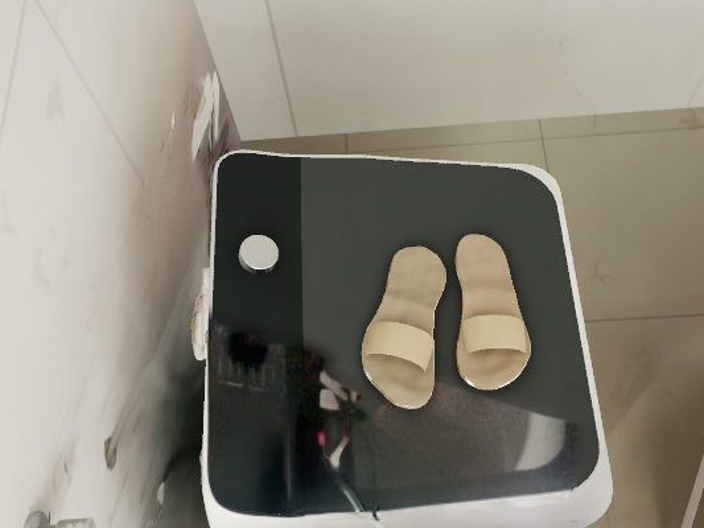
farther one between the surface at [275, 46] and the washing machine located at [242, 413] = surface at [275, 46]
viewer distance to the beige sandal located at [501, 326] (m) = 1.17
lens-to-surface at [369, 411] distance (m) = 1.15
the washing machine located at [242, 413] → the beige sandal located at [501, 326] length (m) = 0.40
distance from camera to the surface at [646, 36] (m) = 2.12
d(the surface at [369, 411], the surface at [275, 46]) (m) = 1.26
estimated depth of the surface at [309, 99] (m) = 2.31
